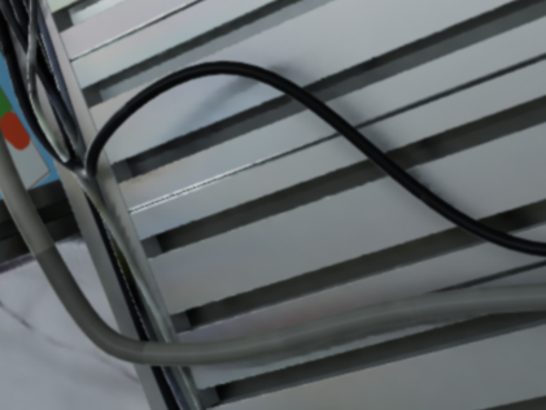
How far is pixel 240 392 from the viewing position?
2.506 ft

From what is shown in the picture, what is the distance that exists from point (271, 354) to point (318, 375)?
3.0cm

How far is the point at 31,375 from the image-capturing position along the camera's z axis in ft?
3.126

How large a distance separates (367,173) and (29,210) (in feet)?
0.602

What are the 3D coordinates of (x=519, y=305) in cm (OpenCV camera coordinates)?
(10.1, 4.2, 61.9)

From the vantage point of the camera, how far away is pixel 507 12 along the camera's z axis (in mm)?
610

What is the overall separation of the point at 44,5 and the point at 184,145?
101 millimetres

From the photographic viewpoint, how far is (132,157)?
2.511ft

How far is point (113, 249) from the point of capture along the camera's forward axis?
0.775m

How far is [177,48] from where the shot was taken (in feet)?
2.386

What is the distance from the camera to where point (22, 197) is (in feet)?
2.501

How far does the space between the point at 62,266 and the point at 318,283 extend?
13.3cm

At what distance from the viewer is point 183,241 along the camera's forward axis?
0.760m

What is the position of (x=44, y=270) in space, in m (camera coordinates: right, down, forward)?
(-0.111, 0.032, 0.758)

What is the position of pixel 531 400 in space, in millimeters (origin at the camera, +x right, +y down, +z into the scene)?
(112, 85, 657)

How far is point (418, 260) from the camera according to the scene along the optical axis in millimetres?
670
